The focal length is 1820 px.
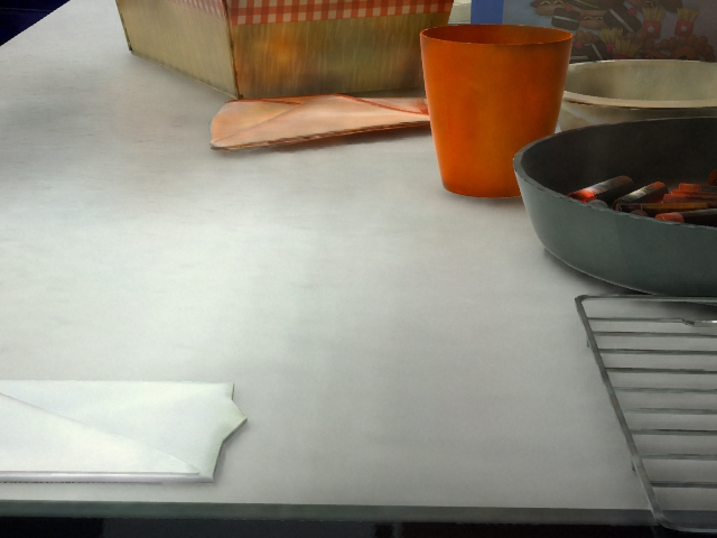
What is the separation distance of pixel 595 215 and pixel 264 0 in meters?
0.463

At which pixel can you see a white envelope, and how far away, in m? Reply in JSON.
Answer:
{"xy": [12, 432], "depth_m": 0.577}

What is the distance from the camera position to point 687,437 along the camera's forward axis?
0.594 m

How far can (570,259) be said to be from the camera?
2.556 ft

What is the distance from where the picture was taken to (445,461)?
22.58 inches

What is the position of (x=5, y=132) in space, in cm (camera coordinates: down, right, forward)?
(-8.1, -21.0, 108.3)

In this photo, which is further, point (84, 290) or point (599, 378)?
point (84, 290)

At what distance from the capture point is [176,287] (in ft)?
2.505

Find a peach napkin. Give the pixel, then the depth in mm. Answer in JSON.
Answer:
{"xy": [263, 114], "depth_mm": 1111}

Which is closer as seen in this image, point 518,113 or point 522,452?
point 522,452

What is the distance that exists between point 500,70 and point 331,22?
1.036 feet

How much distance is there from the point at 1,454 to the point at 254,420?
0.088m

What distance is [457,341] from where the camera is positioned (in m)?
0.693

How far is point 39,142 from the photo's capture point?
3.459 ft

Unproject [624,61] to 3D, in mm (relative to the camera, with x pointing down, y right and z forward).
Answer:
(-124, 158, 1081)

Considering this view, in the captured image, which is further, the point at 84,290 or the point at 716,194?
the point at 716,194

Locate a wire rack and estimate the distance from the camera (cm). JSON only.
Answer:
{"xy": [660, 518], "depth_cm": 50.9}

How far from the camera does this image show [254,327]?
0.709m

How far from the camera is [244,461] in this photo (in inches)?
22.57

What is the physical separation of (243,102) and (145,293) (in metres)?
0.409

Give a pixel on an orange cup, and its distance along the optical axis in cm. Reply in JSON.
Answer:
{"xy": [499, 89], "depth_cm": 89.3}
